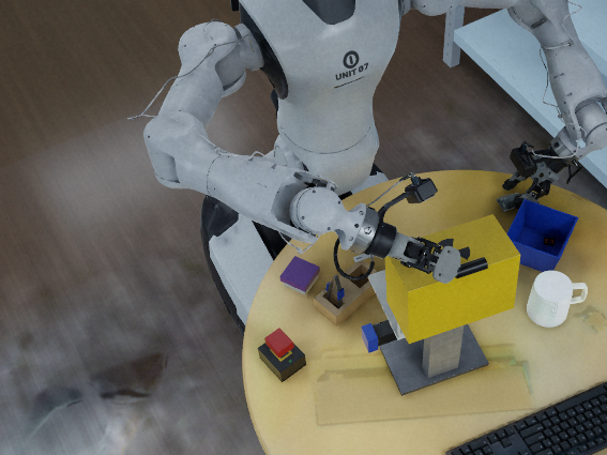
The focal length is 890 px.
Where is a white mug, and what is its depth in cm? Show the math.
Location: (555, 306)
Edge pixels: (543, 326), (566, 276)
Span in pixels = sqrt((566 - 543)^2 + (326 - 276)^2) = 55 px
True span ≈ 12.3 cm
Distance from the camera = focal length * true span / span in pixels = 890 * 12.3 / 55 = 199.0 cm
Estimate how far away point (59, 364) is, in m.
2.787
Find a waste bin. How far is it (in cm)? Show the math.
Location: (550, 225)
Edge pixels: (524, 265), (551, 207)
Span in pixels = sqrt((551 - 524)^2 + (265 - 207)^2) = 64 px
True span ≈ 14.5 cm
Distance from the camera = focal length * true span / span in pixels = 890 * 14.5 / 64 = 201.6 cm
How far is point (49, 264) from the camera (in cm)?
302.3
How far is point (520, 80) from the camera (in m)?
3.208
